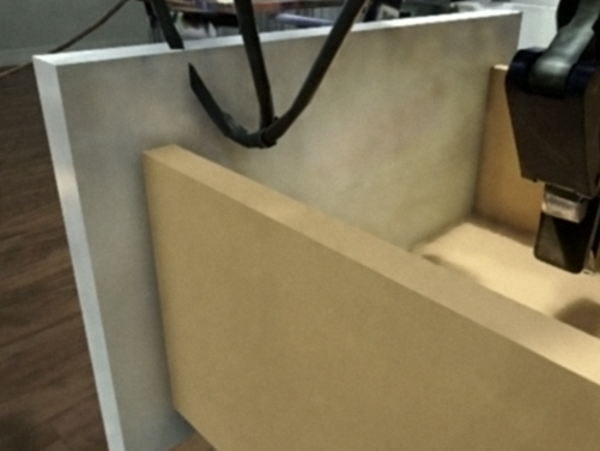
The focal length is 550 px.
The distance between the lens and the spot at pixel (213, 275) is 18 centimetres.
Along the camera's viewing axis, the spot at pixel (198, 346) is 20 centimetres out.
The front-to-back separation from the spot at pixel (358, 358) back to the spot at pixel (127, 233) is 6 centimetres.
